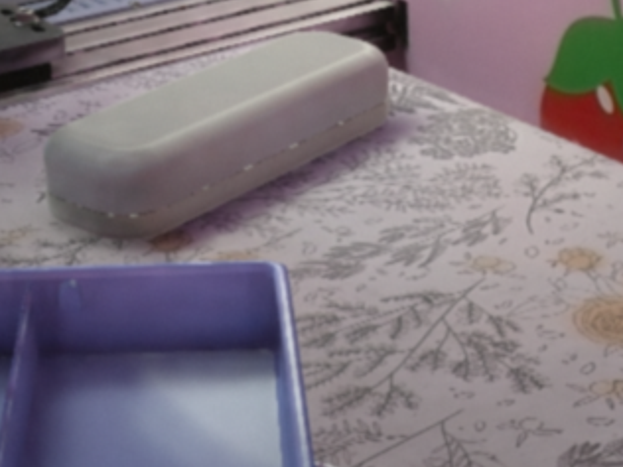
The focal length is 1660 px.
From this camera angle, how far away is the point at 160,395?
39.0 cm

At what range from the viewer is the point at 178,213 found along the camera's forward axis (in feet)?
2.348

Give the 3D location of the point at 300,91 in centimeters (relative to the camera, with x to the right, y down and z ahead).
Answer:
(-0.5, -6.6, 76.7)

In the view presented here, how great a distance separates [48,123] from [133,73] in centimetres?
8.0

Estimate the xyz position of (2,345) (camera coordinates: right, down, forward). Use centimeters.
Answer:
(-7.5, 2.7, 40.6)

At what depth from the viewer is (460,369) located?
609mm

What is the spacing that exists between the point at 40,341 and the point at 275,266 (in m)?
0.060

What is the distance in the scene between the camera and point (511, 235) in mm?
709

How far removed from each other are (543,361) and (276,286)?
24.3cm

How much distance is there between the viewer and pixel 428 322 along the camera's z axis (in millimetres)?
641

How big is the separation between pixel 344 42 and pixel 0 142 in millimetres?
174

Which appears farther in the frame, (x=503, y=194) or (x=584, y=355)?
(x=503, y=194)

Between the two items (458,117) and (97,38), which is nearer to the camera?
(458,117)

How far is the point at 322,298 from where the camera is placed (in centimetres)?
66.0

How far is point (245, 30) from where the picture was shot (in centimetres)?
96.4

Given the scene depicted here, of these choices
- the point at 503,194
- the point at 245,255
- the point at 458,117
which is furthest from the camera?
the point at 458,117

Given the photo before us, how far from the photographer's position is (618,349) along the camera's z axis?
619 millimetres

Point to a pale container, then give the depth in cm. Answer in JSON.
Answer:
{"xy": [235, 103], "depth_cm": 74.6}
